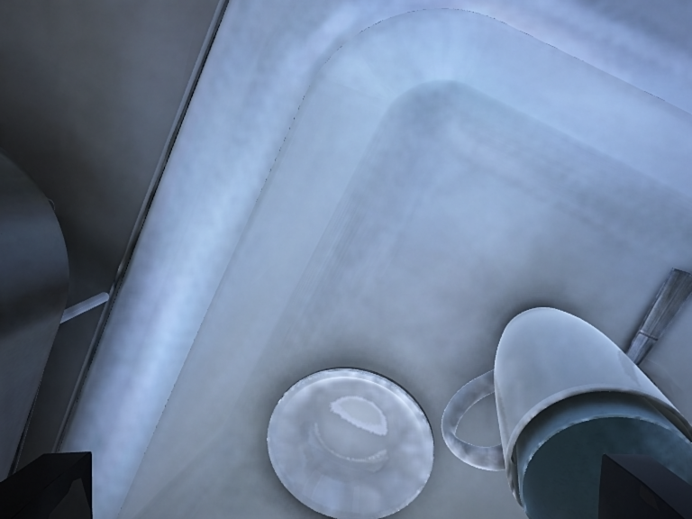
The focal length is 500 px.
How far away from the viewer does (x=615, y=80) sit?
7.28 inches

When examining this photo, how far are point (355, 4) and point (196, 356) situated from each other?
18.1 cm

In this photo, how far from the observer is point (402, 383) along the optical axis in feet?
1.408

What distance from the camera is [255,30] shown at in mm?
190

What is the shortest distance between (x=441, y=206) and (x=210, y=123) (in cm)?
23.0

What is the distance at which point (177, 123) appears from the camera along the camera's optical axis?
222 mm

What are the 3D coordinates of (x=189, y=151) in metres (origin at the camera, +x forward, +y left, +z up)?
(0.208, 0.065, 0.045)

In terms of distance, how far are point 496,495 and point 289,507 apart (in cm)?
18.1

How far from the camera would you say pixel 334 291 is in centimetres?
41.1

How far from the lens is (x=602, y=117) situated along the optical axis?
24.1 centimetres

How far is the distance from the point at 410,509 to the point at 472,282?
0.218 metres

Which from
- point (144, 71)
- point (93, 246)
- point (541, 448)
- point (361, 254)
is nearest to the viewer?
point (144, 71)

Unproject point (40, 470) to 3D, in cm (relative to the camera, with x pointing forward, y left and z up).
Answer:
(7.1, 4.3, -3.0)

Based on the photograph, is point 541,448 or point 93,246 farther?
point 541,448

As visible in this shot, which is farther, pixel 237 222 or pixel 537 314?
pixel 537 314

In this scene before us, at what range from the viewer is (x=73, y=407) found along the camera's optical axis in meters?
0.270

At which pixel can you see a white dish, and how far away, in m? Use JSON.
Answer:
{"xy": [376, 468], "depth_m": 0.442}

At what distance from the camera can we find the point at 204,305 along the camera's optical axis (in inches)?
9.29

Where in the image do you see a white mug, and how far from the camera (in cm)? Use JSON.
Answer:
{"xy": [538, 375], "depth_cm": 28.3}
